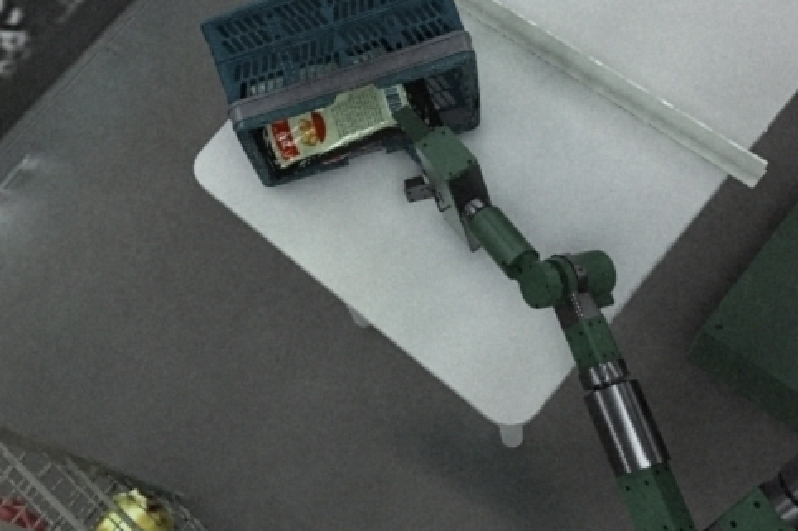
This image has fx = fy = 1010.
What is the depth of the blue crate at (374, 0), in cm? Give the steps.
True size: about 29.2 cm
Opposite edges: (228, 116), (463, 27)
Size in pixels = sqrt((463 - 228)^2 + (116 - 27)^2) = 251 px
Distance from the camera = focal length * true size / size in pixels = 1010 * 29.2 / 251 = 117.5 cm
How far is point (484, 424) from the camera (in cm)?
195.5
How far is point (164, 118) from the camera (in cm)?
237.6
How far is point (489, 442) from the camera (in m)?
1.940
